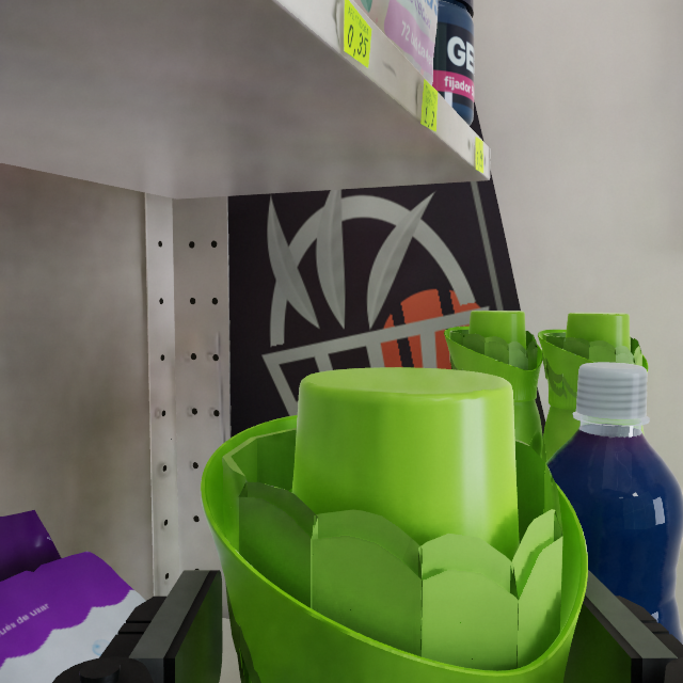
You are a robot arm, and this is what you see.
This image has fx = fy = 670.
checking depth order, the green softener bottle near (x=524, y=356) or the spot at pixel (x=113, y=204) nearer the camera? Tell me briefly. Should be the green softener bottle near (x=524, y=356).
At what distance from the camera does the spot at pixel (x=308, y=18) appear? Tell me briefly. I'd estimate 22 cm.
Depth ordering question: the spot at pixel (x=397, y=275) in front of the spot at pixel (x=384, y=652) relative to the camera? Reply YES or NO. NO
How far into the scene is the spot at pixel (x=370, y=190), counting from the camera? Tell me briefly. Roughly 61 cm.
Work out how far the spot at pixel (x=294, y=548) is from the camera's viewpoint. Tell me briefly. 10 cm from the camera.
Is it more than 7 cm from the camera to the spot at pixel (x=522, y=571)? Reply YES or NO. YES
